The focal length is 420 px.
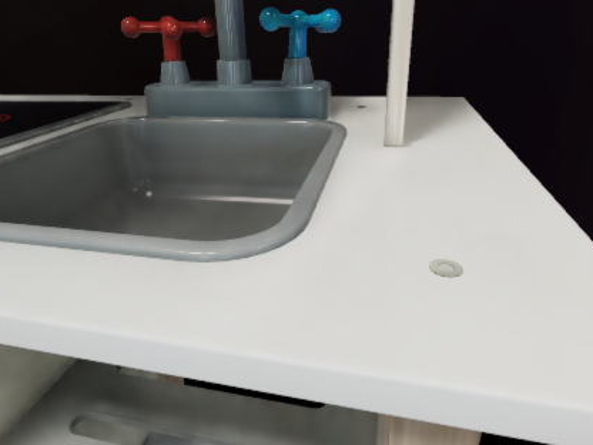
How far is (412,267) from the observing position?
0.107 metres

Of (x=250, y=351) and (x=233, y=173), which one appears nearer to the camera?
(x=250, y=351)

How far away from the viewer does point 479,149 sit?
19.9cm

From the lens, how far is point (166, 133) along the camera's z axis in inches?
10.81

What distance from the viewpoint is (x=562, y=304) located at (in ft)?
0.305

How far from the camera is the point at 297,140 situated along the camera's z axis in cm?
25.8

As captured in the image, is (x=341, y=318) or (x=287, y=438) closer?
(x=341, y=318)

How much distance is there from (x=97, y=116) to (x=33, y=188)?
10.3cm

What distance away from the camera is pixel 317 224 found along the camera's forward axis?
0.426 feet

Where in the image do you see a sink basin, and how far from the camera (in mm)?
(274,164), 267 mm

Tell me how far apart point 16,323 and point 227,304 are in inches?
1.84

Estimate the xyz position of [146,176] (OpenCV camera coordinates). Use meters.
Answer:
(-0.107, -0.034, 0.289)

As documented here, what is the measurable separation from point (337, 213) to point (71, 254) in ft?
0.262

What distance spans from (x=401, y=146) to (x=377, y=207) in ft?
0.248

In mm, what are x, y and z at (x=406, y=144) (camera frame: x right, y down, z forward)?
(55, -40, 209)

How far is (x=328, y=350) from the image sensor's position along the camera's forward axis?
0.081 m

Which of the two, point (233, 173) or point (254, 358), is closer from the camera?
point (254, 358)

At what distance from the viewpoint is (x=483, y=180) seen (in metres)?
0.161
